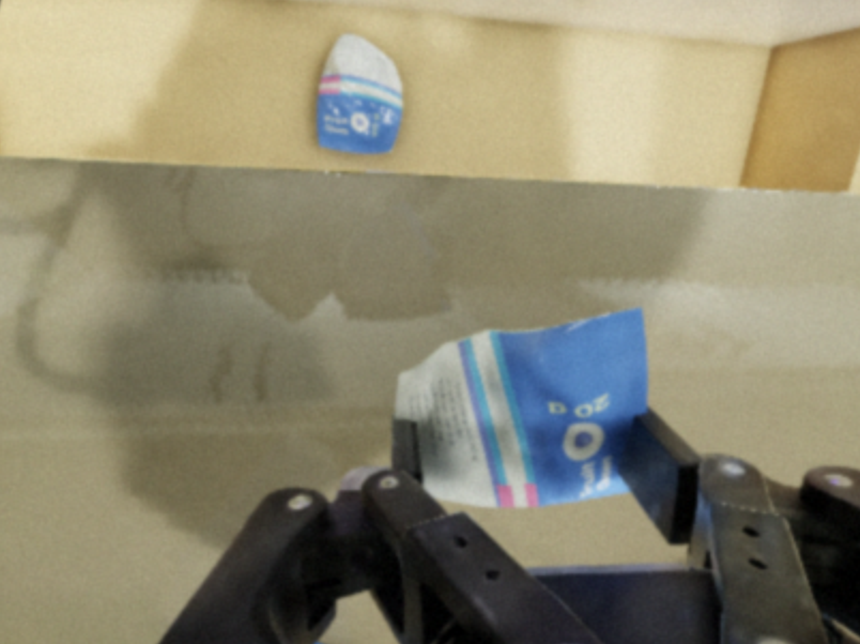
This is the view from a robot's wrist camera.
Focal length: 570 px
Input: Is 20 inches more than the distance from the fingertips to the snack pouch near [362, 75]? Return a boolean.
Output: True
